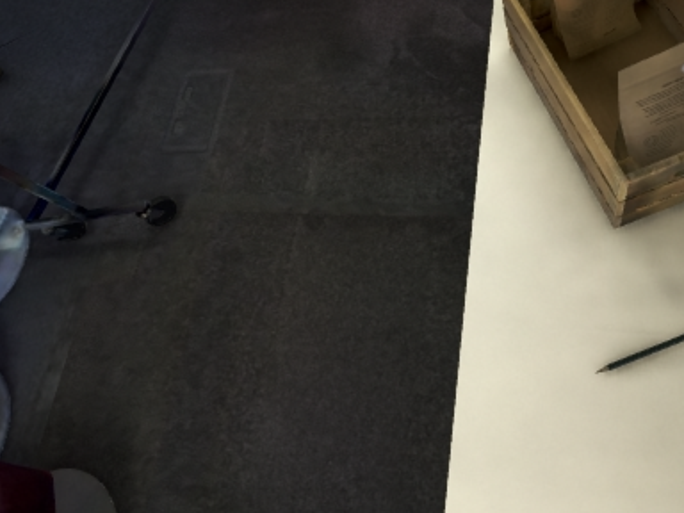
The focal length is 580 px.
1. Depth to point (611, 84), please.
0.80 m
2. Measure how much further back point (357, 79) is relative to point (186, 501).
0.27 m
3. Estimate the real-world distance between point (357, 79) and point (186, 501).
1.35 m
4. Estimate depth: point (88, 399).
1.85 m
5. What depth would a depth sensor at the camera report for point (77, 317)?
1.97 m
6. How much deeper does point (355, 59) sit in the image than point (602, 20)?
1.16 m
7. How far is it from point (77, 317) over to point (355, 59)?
1.25 m
